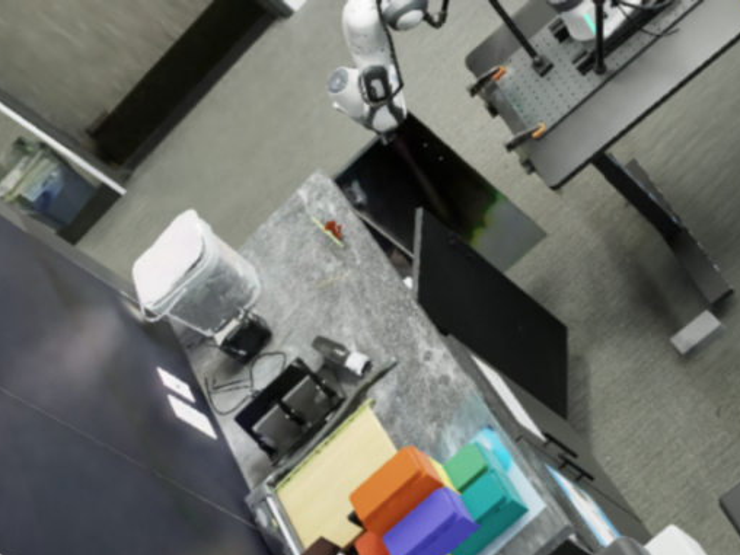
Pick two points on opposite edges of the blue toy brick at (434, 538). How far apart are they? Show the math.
Physical size ≈ 12.1 cm
Opposite edges: (410, 511), (448, 554)
Size in pixels = √((448 - 410)² + (554 - 511)²) = 57 px
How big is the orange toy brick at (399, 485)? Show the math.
Physical size ≈ 20.0 cm
Opposite edges: (360, 519), (430, 460)
Size in pixels = √((430 - 360)² + (519 - 460)²) = 92 px
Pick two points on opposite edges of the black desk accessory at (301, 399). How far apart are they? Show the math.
Physical size ≈ 26.2 cm
Opposite edges: (256, 442), (332, 370)
Size in pixels = √((332 - 256)² + (442 - 370)²) = 105 px
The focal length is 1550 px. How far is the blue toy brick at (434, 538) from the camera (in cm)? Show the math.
Distance from the camera = focal length · physical size / size in pixels = 1550 · 12.1 / 57 = 329.0 cm
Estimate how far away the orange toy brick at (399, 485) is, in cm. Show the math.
Distance from the camera = focal length · physical size / size in pixels = 1550 · 20.0 / 92 = 337.0 cm
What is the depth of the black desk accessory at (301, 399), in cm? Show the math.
Distance from the camera = focal length · physical size / size in pixels = 1550 · 26.2 / 105 = 386.8 cm
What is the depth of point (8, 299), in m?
3.628
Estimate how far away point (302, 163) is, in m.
5.780
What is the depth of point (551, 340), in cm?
435.1
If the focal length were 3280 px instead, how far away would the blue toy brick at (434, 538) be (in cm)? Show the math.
Distance from the camera = focal length · physical size / size in pixels = 3280 · 12.1 / 57 = 696.3 cm
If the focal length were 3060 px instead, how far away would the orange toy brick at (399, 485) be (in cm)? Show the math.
Distance from the camera = focal length · physical size / size in pixels = 3060 · 20.0 / 92 = 665.2 cm
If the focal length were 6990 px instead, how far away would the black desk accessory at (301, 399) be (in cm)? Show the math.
Distance from the camera = focal length · physical size / size in pixels = 6990 · 26.2 / 105 = 1744.2 cm
